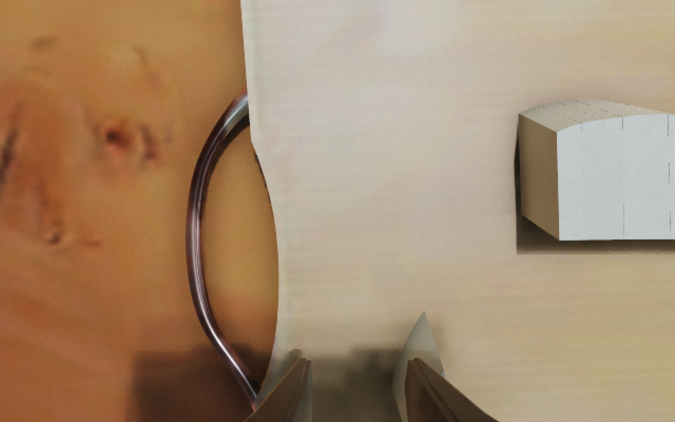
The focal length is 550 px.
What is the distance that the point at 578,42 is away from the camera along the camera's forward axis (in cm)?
17.3

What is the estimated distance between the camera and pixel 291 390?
9.5 cm

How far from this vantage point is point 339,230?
0.573 feet

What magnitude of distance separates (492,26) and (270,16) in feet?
0.228

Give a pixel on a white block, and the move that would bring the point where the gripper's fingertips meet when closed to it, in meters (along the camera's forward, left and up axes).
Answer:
(591, 191), offset (0.022, -0.062, 0.041)

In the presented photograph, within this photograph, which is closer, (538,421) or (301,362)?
(301,362)

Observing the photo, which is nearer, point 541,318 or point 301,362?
point 301,362

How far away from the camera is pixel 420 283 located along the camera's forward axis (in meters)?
0.176

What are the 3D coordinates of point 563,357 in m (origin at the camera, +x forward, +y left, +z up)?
(0.177, -0.073, -0.047)

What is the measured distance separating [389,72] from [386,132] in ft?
0.062

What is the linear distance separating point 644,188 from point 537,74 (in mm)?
50

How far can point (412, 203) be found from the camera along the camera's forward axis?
0.175 metres

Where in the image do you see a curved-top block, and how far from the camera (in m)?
(540, 170), 0.158 m

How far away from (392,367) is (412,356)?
0.012m

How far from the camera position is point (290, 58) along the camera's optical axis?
17.2 centimetres

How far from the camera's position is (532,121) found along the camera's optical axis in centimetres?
16.3

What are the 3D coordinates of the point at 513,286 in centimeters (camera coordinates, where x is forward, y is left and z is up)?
(17.6, -5.6, -2.4)

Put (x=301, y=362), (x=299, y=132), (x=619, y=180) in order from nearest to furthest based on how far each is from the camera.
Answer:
(x=301, y=362) < (x=619, y=180) < (x=299, y=132)

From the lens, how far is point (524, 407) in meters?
0.178
